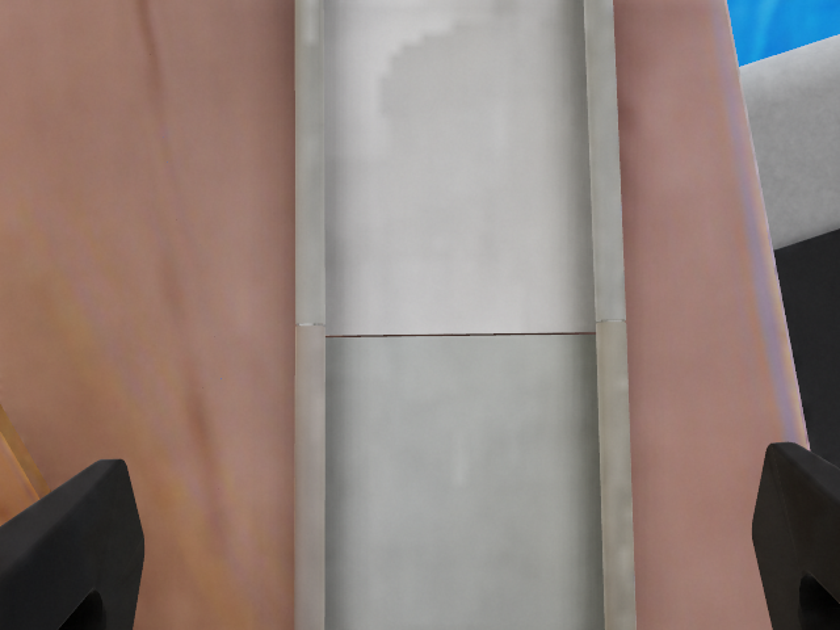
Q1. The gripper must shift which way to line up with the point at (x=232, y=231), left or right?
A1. Left.

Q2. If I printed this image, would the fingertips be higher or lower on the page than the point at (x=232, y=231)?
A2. Lower.

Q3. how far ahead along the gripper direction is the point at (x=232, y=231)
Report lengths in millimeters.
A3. Approx. 81 mm.

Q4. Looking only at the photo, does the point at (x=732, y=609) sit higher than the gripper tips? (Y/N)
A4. N.

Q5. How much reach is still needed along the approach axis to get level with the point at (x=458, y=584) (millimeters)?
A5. Approx. 30 mm.

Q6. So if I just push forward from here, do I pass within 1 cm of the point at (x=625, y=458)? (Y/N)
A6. N.

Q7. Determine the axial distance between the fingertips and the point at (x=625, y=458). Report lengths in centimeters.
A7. Approx. 2.7 cm.

